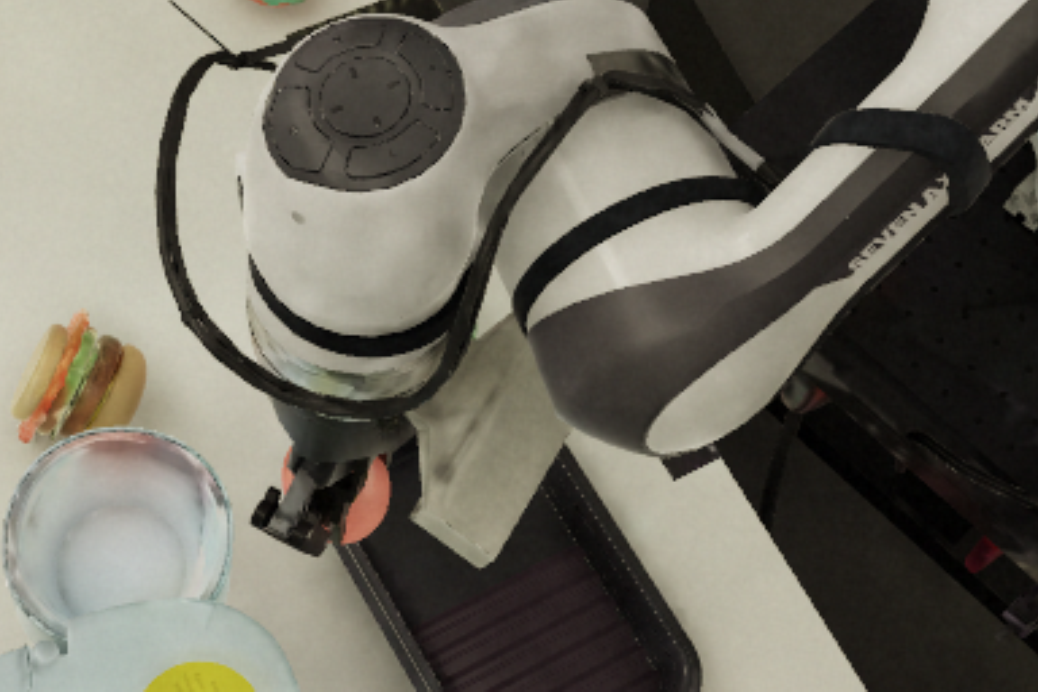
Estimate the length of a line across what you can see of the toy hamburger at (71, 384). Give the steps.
Actual size: about 7.5 cm
Opposite edges: (27, 362), (135, 416)
Apparent size = sqrt((135 - 27)^2 + (416 - 362)^2) = 121 px
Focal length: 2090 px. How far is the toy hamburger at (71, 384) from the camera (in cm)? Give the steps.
Distance = focal length * actual size / apparent size = 2090 * 7.5 / 121 = 129.5 cm
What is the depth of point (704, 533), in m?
1.259
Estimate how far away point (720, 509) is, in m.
1.267
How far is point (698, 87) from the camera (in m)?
2.241
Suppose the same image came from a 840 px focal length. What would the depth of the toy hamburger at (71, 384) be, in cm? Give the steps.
Distance = focal length * actual size / apparent size = 840 * 7.5 / 121 = 52.1 cm
